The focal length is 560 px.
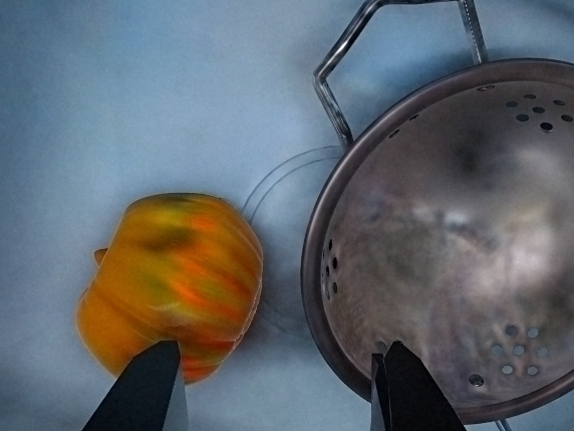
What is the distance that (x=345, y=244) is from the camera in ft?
0.520

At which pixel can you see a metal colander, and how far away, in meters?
(505, 232), 0.172 meters

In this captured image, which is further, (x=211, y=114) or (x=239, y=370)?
(x=239, y=370)

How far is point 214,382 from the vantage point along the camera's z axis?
18.8 cm

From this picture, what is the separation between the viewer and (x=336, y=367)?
144mm

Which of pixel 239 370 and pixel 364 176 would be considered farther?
pixel 239 370

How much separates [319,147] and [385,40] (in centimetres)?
3.5

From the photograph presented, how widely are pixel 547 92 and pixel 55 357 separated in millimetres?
161

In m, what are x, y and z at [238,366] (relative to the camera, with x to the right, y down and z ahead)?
(-0.016, 0.050, 0.187)

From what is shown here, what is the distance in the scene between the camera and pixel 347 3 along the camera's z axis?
0.496 feet

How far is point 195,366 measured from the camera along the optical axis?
154 mm

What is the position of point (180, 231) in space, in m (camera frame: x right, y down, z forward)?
(-0.028, 0.004, 0.148)

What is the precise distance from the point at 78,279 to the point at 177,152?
50 millimetres

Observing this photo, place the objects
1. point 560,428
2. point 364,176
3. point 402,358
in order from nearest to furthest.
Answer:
1. point 402,358
2. point 364,176
3. point 560,428

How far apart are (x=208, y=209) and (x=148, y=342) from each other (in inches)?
1.54

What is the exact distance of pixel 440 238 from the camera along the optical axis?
17.2 cm

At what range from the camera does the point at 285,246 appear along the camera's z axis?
17.7cm

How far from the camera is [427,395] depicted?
0.119 meters

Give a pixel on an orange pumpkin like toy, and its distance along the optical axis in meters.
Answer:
(191, 252), 0.146 meters
